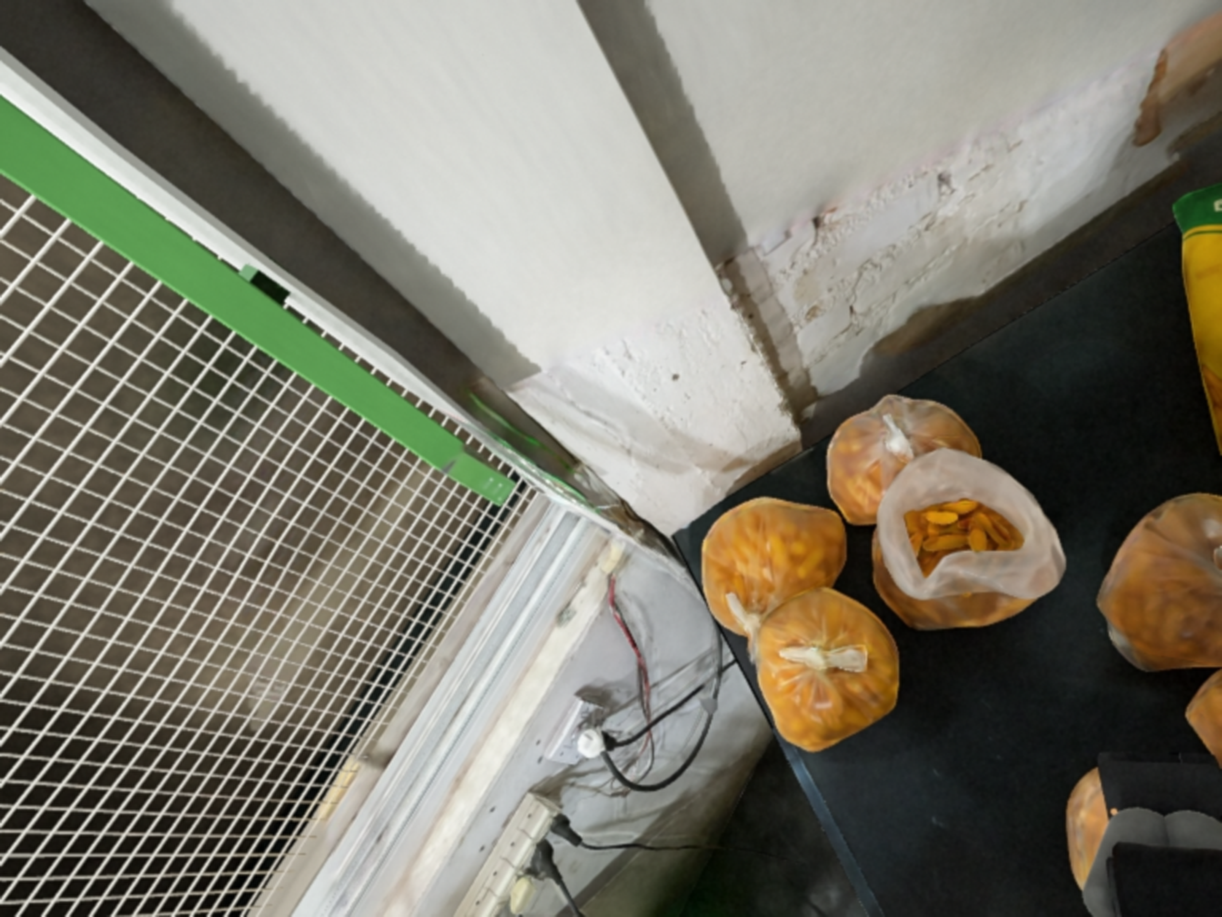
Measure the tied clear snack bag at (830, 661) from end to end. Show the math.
Actual size ≈ 14.3 cm
Edges: (764, 695), (889, 632)
Apparent size = √((889 − 764)² + (695 − 632)²) = 140 px
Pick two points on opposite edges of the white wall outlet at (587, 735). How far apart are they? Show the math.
Actual size ≈ 9.4 cm
Edges: (572, 763), (604, 707)
Apparent size = √((604 − 572)² + (763 − 707)²) = 64 px
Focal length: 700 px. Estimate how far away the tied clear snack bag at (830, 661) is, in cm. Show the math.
Depth = focal length × actual size ÷ apparent size = 700 × 14.3 ÷ 140 = 71.5 cm
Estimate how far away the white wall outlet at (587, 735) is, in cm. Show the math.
Depth = focal length × actual size ÷ apparent size = 700 × 9.4 ÷ 64 = 102.8 cm
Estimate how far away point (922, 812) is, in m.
0.699
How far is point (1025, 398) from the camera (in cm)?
83.3
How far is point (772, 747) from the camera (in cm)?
176.2
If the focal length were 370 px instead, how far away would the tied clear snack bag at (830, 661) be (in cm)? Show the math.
Depth = focal length × actual size ÷ apparent size = 370 × 14.3 ÷ 140 = 37.8 cm
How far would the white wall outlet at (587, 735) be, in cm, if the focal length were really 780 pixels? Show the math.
Depth = focal length × actual size ÷ apparent size = 780 × 9.4 ÷ 64 = 114.6 cm
